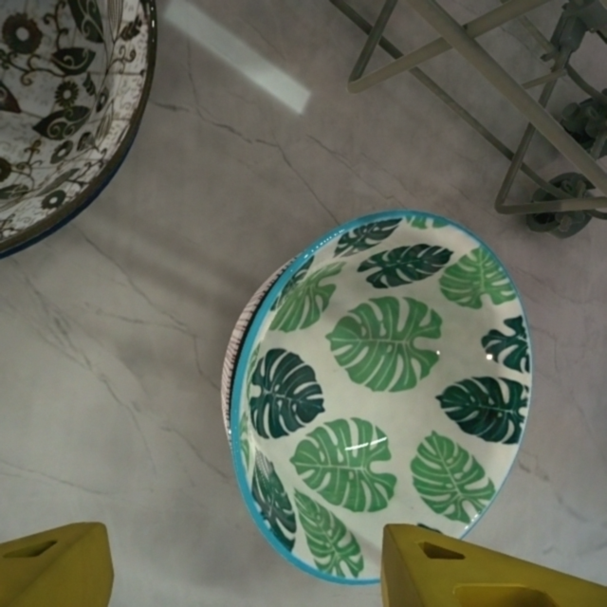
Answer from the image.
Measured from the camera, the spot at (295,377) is 8.1 inches away.
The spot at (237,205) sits 8.6 inches from the camera.
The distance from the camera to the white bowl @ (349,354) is 8.5 inches.
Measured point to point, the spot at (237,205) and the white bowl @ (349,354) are 3.0 inches apart.
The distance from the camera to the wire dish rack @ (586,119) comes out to 10.7 inches.
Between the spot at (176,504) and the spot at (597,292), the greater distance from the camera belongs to the spot at (597,292).
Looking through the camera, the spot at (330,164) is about 9.3 inches away.
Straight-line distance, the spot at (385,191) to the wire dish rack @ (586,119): 4.5 inches.
